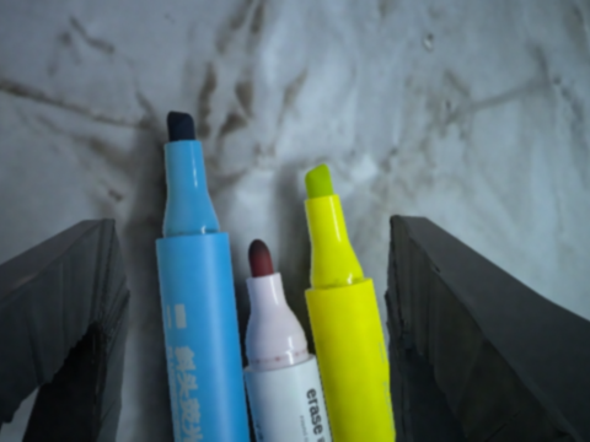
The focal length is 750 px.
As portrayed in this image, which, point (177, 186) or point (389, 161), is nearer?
point (177, 186)

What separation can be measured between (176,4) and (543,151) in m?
0.10

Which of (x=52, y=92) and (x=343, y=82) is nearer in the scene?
(x=52, y=92)

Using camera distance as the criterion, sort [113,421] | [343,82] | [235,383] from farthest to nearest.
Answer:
[343,82], [235,383], [113,421]

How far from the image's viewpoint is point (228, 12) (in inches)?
6.67

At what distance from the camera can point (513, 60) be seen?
192 millimetres

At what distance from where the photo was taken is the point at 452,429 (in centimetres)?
8.2

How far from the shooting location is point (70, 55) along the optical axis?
15.8 cm

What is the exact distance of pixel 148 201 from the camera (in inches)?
6.33

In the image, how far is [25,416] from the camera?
15.0cm

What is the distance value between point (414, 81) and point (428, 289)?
121 millimetres

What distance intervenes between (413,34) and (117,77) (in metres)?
0.07

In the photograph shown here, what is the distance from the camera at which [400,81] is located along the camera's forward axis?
0.18 m

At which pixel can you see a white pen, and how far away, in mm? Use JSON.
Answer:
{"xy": [282, 344], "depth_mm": 153}

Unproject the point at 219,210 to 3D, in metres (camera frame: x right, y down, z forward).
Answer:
(-0.017, -0.002, 0.166)

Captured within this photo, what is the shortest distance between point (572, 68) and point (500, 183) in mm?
38

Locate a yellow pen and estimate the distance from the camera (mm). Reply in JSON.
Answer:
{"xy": [371, 414], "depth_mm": 157}

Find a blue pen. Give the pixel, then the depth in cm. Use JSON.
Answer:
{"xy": [182, 278], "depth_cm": 14.8}

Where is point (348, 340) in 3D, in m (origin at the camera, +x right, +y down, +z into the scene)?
(0.011, 0.025, 0.157)

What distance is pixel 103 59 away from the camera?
16.0 cm
